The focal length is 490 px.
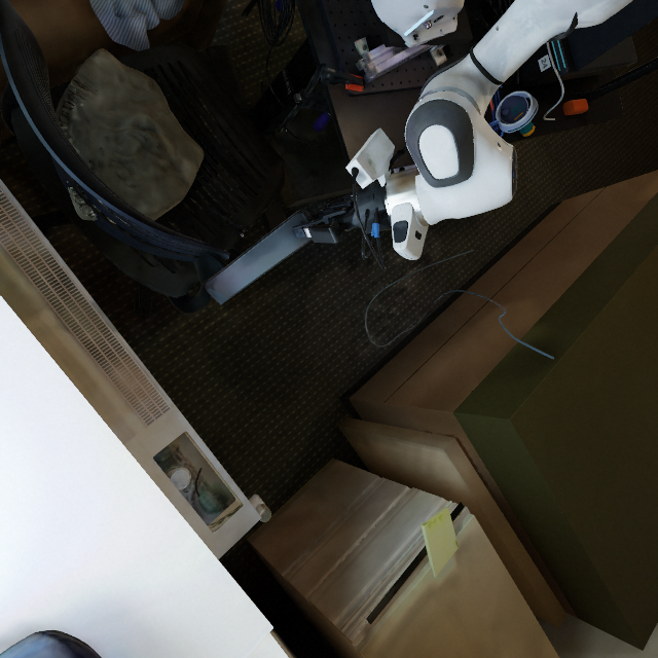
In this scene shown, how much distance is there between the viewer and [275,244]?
2.788 feet

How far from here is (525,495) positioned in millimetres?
1212

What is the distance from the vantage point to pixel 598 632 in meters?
1.352

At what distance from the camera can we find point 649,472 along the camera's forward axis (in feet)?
4.283

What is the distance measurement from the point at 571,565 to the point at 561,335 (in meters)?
0.585

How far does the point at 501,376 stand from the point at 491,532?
44.1 cm

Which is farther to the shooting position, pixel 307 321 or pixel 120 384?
pixel 307 321

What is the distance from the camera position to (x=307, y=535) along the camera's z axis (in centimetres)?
139.1

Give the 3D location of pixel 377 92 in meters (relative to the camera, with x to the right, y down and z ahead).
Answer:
(0.103, -0.501, 1.046)

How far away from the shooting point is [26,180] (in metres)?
1.333

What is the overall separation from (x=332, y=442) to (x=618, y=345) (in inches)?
36.54

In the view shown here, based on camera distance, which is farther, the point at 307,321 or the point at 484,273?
the point at 484,273

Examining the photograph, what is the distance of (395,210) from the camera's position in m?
0.717

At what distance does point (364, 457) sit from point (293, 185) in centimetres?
94.1

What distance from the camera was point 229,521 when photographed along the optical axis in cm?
98.1

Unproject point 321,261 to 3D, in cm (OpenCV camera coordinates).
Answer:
(-2.7, -23.7, 174.4)

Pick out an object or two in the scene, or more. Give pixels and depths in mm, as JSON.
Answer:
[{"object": "white vr hand controller", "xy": [511, 114], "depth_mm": 1205}, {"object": "black chair", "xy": [157, 258], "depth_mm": 1133}]

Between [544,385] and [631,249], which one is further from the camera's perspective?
[631,249]
